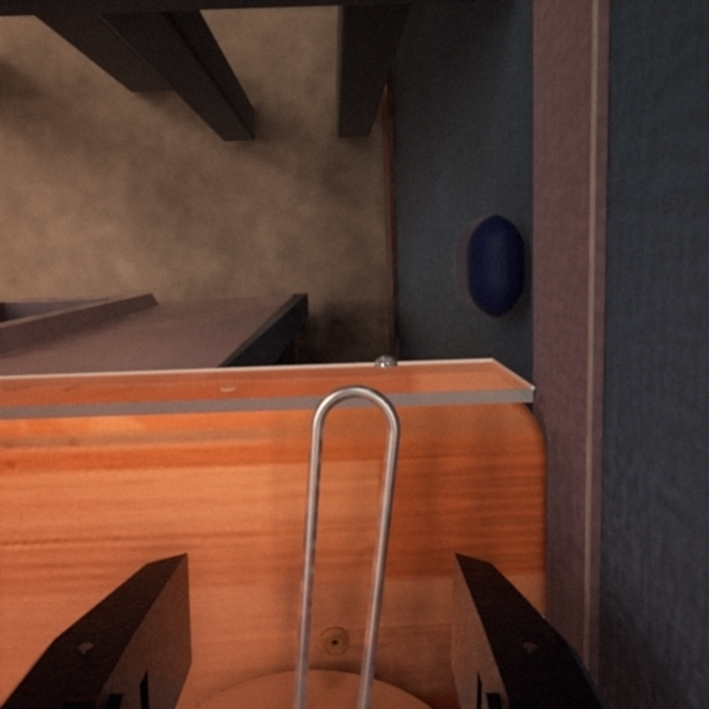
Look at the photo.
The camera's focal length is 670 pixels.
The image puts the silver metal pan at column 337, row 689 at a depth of 156 mm.
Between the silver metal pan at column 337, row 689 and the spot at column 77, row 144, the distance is 564 mm.
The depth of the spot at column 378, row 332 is 626 mm.
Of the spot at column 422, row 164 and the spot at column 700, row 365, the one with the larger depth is the spot at column 422, row 164.
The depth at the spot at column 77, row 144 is 591 mm.
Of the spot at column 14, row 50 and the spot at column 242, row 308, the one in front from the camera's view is the spot at column 242, row 308.
